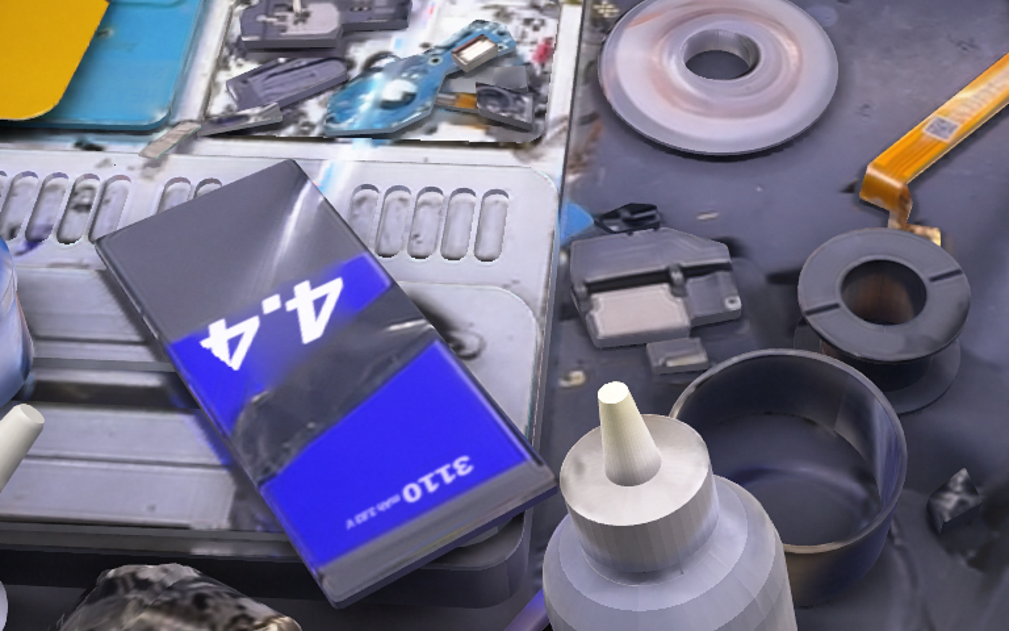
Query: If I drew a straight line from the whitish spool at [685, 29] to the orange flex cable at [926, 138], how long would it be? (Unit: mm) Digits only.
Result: 60
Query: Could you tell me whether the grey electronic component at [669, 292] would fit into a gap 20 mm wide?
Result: No.
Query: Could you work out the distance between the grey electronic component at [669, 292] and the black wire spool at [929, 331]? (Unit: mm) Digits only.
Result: 55
